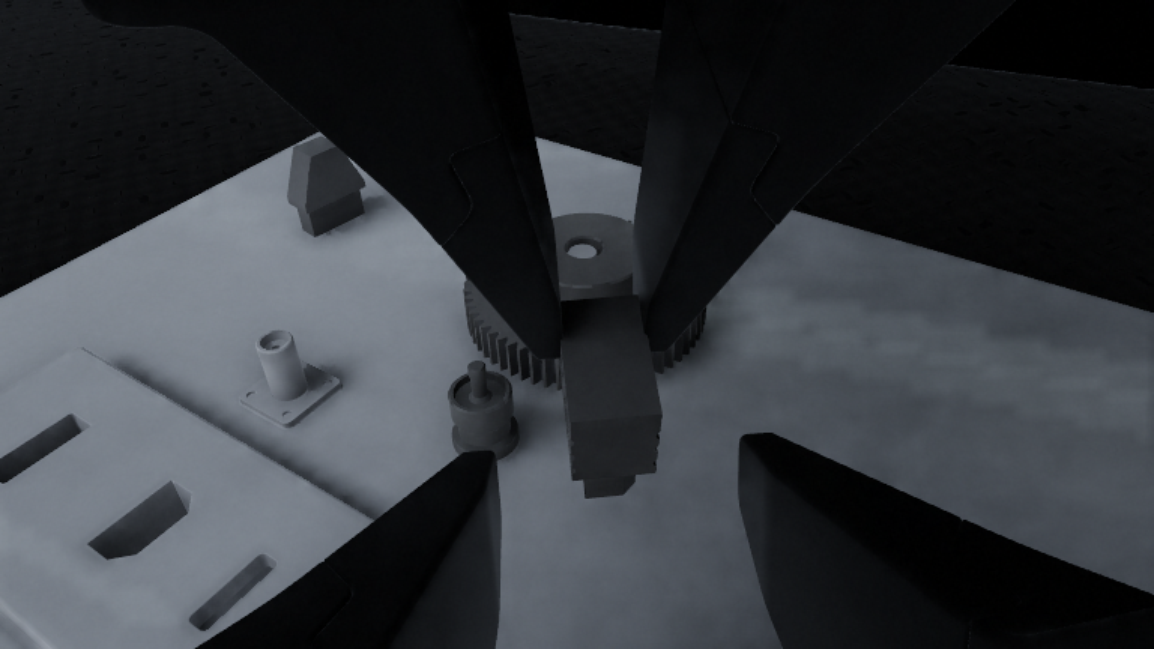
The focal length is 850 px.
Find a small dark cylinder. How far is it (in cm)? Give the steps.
Location: (475, 409)
Opposite edges: (451, 414), (513, 407)
Span in the image = sqrt((513 - 451)**2 + (414 - 407)**2) = 62 px
True span ~ 1.3 cm
Distance from the camera = focal length * true span / span in the image = 850 * 1.3 / 62 = 17.8 cm
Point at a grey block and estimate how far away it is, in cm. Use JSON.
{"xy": [591, 358], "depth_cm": 11.8}
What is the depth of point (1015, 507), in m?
0.172
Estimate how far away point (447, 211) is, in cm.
8.9
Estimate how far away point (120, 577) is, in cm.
15.5
